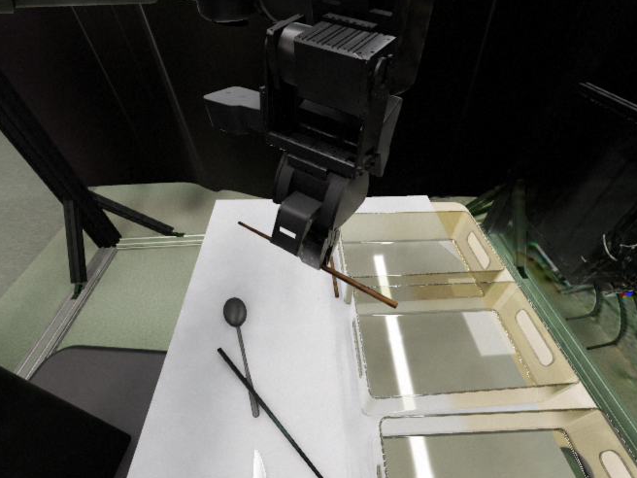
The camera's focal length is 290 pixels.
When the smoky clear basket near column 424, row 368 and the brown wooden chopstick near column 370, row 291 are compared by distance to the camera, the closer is the brown wooden chopstick.
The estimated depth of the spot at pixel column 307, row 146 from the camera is 262 mm.
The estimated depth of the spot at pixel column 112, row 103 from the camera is 1670 mm.
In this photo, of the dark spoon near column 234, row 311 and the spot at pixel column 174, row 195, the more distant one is the spot at pixel column 174, row 195.
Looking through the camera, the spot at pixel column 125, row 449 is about 645 mm away.
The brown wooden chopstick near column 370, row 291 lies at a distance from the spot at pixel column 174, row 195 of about 1814 mm.
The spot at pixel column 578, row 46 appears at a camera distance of 961 mm.
